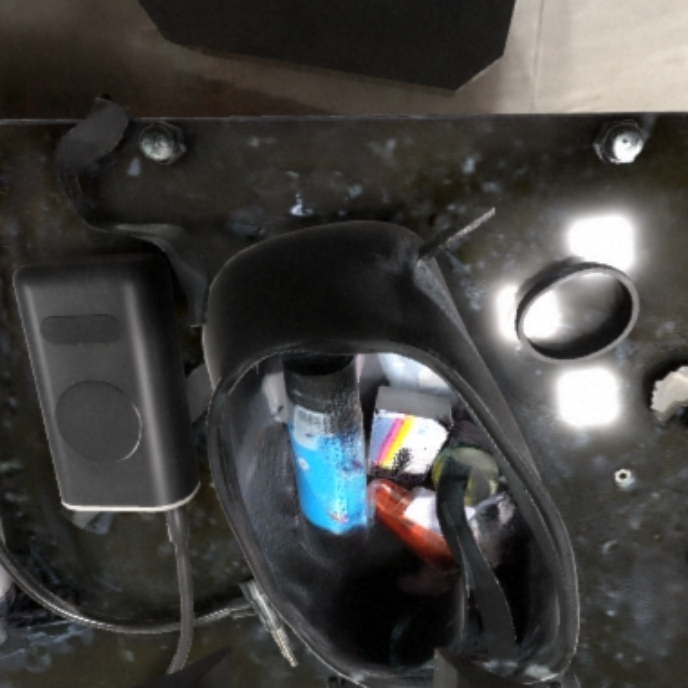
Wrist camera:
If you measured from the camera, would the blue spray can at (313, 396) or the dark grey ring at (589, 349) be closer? The blue spray can
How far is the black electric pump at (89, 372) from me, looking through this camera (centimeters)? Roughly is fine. ~34 centimetres
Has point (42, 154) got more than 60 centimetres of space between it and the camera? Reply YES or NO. NO
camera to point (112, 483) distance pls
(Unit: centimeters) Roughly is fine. ~35 centimetres
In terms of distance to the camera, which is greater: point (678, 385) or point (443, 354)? Point (678, 385)
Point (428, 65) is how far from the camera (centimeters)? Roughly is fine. ~105 centimetres
